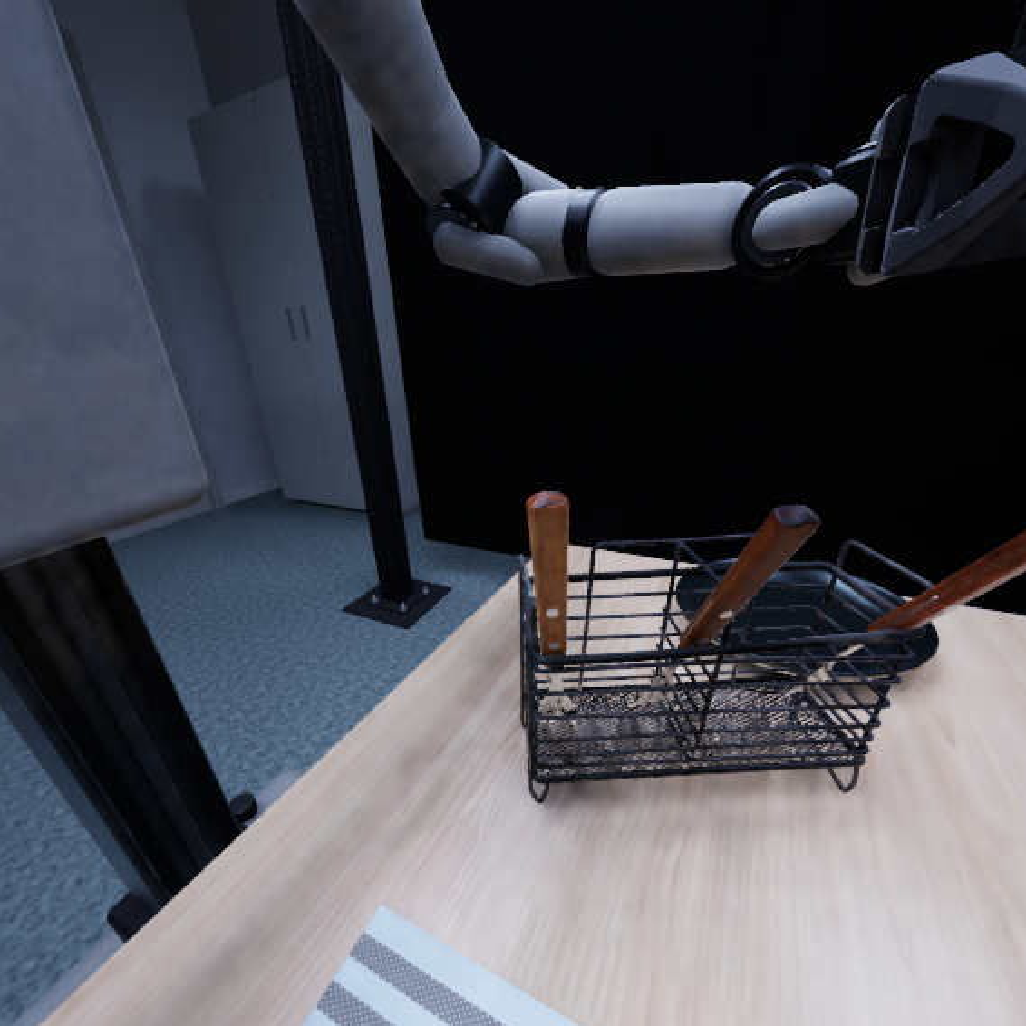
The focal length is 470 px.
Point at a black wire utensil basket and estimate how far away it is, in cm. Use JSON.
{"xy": [834, 640], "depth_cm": 23.5}
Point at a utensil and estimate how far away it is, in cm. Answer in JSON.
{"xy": [551, 548], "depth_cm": 19.3}
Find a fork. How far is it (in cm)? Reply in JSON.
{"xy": [713, 619], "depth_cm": 22.2}
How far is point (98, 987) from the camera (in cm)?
22.7
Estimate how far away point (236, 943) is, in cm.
24.1
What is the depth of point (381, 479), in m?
1.50
